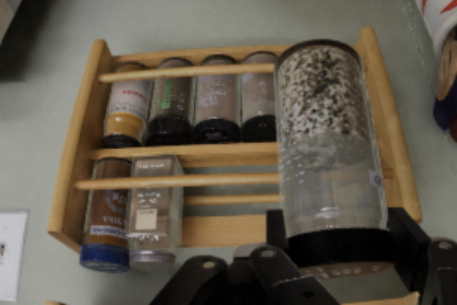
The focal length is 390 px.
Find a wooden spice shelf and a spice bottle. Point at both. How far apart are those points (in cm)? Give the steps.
Wooden spice shelf: at (92, 90), depth ~ 37.3 cm
Spice bottle: at (313, 164), depth ~ 15.5 cm
Gap in the image plane ~ 21.7 cm
Depth gap = 37.3 - 15.5 = 21.8 cm
Distance = sqrt(gap in the image plane**2 + depth gap**2) = sqrt(21.7**2 + 21.8**2) = 30.8 cm
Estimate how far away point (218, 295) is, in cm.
11.3
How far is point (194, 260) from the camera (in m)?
0.117
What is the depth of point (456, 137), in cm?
45.3
